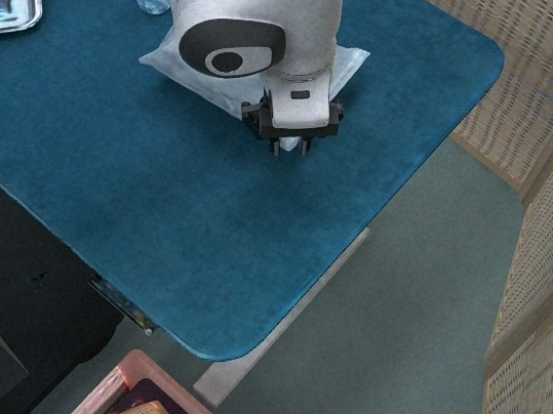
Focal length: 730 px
Ranking point <1, 31> and point <8, 257> by depth, the farther comes out as point <8, 257>.
A string stretched from point <343, 256> to point <314, 47> would measure 106.9 cm.
The distance from point <8, 332> to point <1, 31> is 70.1 cm.
Seen from the camera, point <343, 256> lies at a depth of 179.5 cm.
Of point <300, 123> and point <231, 84>, nearest the camera position is point <300, 123>.
Point <8, 332> sits 157.6 cm from the camera.
